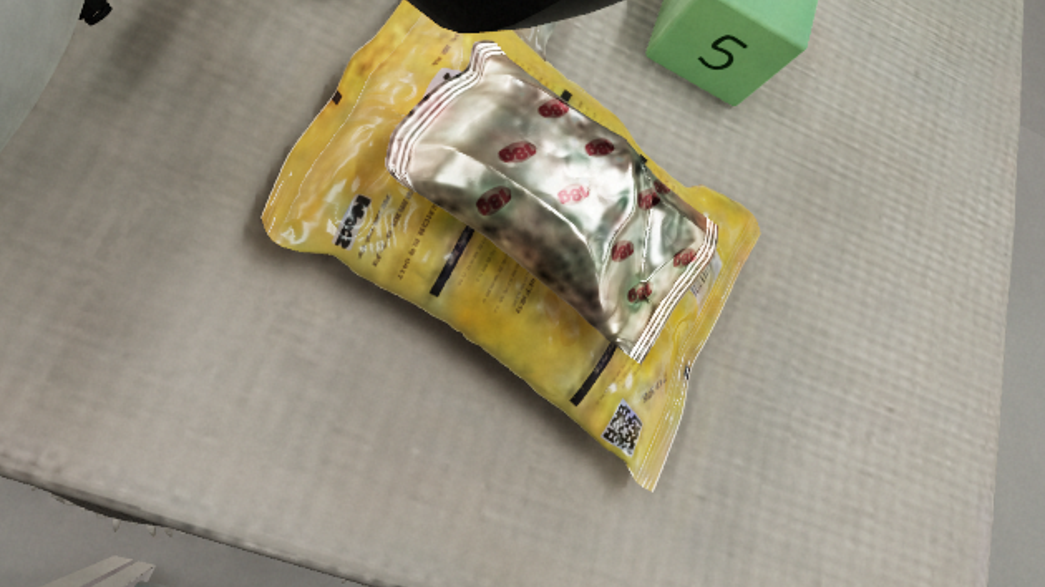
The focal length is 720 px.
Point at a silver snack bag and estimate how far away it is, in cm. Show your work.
Location: (597, 229)
Endpoints: (426, 95), (686, 292)
Size in pixels = √((686 - 426)² + (292 - 95)²) = 326 px
Physical size ≈ 15.5 cm
Depth = focal length · physical size / size in pixels = 720 · 15.5 / 326 = 34.2 cm
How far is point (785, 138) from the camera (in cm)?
48.2
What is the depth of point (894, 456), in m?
0.444
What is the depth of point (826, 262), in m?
0.466
